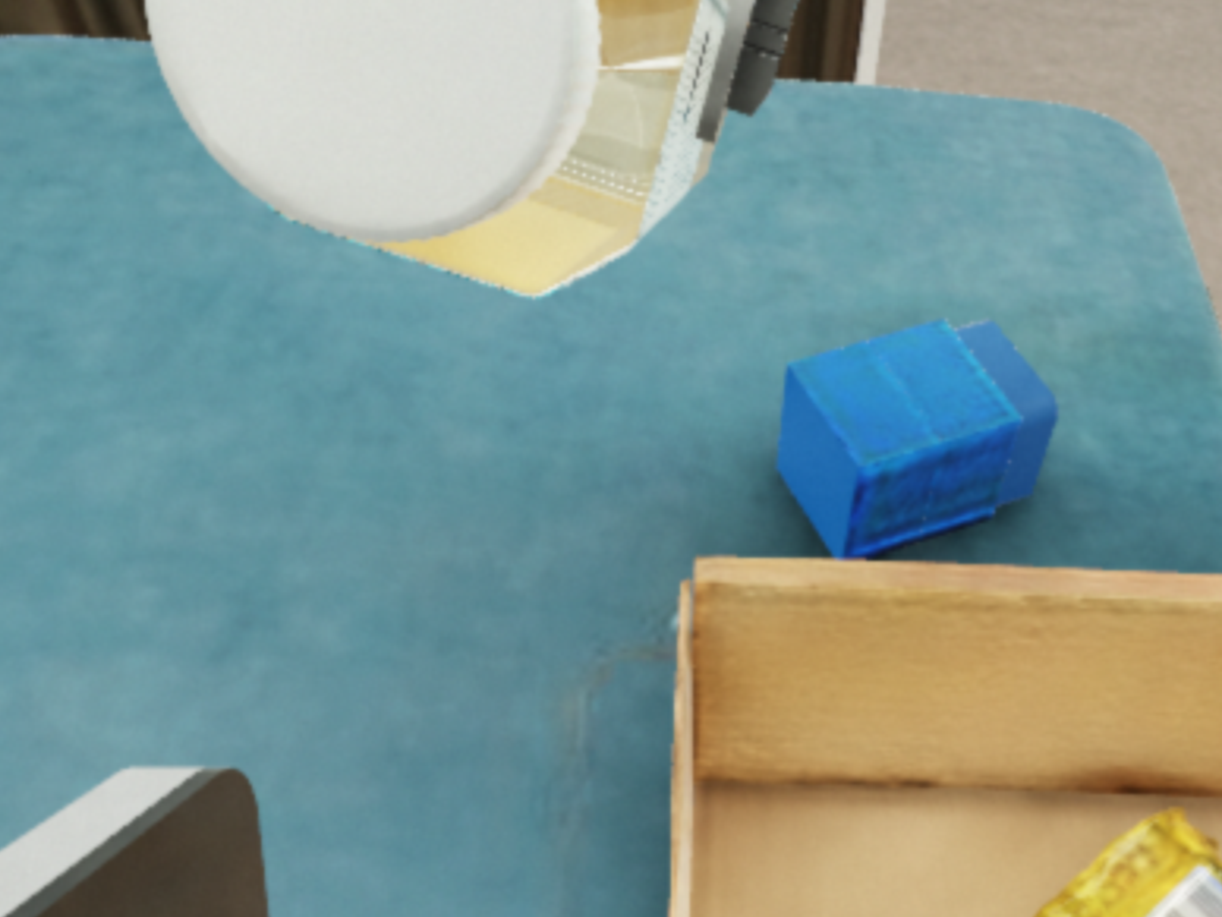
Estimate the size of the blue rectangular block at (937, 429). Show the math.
True size ~ 11.9 cm
Edges: (781, 474), (1054, 396)
Apparent size = sqrt((1054 - 781)**2 + (474 - 396)**2) = 284 px
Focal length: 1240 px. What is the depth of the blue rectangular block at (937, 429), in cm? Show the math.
Depth = focal length * true size / apparent size = 1240 * 11.9 / 284 = 52.0 cm
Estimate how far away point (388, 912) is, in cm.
41.6
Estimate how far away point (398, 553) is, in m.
0.507
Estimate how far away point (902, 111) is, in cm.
72.9
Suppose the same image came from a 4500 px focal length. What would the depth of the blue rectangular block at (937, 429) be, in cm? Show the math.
Depth = focal length * true size / apparent size = 4500 * 11.9 / 284 = 188.6 cm
